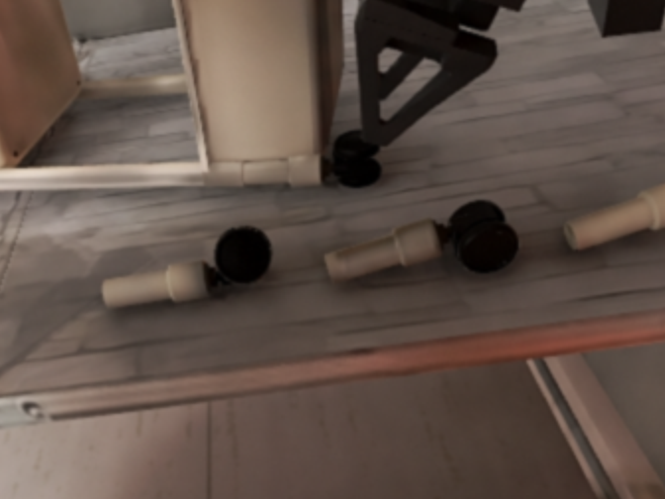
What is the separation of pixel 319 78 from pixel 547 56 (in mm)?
251

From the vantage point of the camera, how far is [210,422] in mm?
871

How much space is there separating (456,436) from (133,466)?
0.413 meters

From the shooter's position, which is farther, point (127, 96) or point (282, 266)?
point (127, 96)

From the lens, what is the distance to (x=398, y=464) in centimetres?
81.7

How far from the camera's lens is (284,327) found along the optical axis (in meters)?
0.329

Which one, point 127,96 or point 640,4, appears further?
point 127,96

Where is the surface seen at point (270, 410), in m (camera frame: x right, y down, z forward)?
(-0.086, 0.220, 0.887)

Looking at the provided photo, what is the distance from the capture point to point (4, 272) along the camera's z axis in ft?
1.253

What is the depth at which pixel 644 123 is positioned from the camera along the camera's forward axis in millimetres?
465

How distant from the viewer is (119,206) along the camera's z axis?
0.433m

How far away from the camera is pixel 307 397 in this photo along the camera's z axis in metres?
0.907

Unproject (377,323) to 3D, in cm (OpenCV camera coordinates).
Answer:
(2.0, 3.6, 32.8)

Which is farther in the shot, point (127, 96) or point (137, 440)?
point (137, 440)

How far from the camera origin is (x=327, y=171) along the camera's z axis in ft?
1.374

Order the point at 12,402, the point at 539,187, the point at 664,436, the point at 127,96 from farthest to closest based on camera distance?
the point at 664,436 → the point at 127,96 → the point at 539,187 → the point at 12,402

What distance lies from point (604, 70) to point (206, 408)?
2.037 feet

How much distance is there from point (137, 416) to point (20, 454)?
0.545 feet

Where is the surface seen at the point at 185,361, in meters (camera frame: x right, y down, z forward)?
(-0.072, 0.055, 0.313)

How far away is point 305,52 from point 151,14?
41.2 centimetres

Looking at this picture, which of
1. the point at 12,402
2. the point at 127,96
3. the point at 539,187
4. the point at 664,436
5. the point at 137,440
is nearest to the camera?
the point at 12,402

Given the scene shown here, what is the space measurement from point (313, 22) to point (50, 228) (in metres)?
0.211

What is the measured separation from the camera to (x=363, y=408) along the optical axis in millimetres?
889
